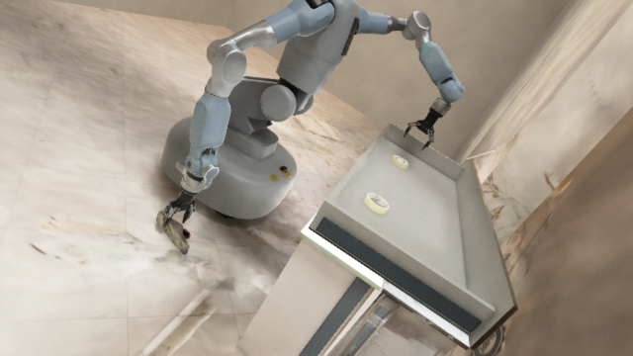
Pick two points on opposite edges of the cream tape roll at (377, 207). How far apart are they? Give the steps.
Physical size ≈ 9.0 cm
Edge pixels: (367, 194), (385, 212)
Size in pixels = √((385 - 367)² + (212 - 194)²) = 25 px
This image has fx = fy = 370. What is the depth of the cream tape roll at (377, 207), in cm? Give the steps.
Depth = focal length × physical size / size in pixels = 370 × 9.0 / 25 = 133.2 cm
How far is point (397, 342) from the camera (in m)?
0.956
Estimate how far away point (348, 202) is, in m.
1.184
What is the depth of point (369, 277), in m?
0.911
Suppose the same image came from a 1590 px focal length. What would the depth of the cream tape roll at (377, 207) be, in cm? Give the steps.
Depth = focal length × physical size / size in pixels = 1590 × 9.0 / 25 = 572.4 cm
